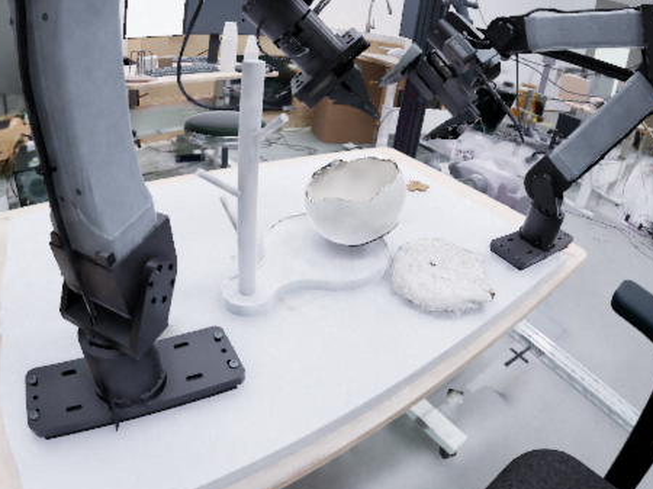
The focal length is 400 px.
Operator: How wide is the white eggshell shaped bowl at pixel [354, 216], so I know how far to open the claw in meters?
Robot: around 0.127 metres
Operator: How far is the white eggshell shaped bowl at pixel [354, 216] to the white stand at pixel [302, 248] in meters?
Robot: around 0.093 metres
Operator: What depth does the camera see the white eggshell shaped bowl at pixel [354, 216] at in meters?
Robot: around 0.469 metres
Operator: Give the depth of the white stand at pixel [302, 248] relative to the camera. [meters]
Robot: around 0.518 metres
